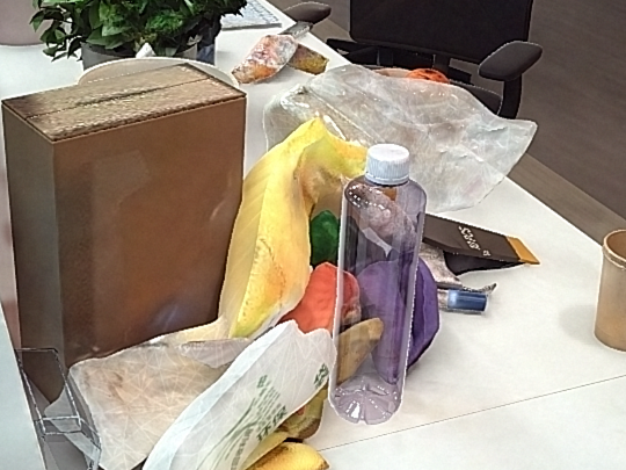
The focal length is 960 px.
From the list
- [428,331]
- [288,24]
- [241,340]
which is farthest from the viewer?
[288,24]

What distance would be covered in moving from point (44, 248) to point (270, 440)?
226 mm

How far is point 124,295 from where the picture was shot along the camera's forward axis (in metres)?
0.76

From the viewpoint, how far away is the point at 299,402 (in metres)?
0.76

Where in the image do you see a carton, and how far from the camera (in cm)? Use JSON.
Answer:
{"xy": [133, 261], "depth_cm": 75.3}

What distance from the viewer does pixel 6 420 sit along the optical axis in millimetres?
262

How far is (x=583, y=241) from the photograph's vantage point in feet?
3.63

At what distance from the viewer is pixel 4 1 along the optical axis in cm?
157.9

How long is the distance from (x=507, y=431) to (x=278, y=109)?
0.39 meters

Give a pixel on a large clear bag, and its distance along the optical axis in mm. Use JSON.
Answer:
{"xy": [449, 176], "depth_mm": 1017}

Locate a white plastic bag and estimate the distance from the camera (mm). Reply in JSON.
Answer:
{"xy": [157, 411], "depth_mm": 757}

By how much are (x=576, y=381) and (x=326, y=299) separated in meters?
0.24

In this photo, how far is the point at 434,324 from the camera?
2.829ft

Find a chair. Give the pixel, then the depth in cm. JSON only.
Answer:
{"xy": [488, 4], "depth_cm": 235.1}

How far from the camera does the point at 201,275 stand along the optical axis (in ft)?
2.64

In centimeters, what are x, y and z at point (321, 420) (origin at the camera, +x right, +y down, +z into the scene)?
(0.7, 15.5, 80.3)

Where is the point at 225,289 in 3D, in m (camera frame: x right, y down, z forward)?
(-0.074, 0.046, 0.810)

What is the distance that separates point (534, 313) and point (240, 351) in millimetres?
345

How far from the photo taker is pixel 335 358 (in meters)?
0.78

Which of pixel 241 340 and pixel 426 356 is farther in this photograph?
pixel 426 356

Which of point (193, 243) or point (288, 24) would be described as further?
point (288, 24)
